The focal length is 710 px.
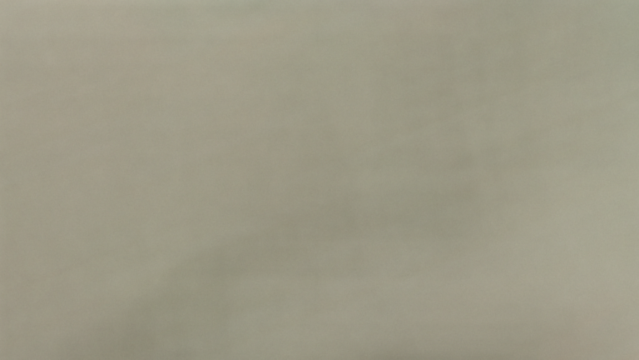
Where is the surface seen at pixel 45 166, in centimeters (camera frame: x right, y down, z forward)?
(-3.5, -0.2, 9.1)

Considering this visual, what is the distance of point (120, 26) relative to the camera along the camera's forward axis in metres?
0.095

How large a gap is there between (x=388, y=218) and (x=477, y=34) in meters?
0.027

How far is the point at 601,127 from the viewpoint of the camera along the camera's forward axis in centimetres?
9.1

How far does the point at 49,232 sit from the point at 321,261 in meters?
0.034

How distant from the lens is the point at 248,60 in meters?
0.093

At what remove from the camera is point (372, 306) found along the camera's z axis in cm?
8.7

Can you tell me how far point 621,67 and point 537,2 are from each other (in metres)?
0.014

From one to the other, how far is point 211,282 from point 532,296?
0.128 ft

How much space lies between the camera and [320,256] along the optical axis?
88mm

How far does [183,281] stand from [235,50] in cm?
3.1

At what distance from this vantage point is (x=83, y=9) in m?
0.095

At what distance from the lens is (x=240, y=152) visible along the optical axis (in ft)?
0.298

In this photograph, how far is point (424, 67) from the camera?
0.093 meters

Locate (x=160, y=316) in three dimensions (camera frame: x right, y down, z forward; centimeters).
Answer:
(-1.9, 1.7, 8.7)

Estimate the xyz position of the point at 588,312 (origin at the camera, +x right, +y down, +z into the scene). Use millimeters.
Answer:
(32, 16, 86)

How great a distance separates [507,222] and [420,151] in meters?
0.014

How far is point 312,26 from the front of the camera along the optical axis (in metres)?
0.094
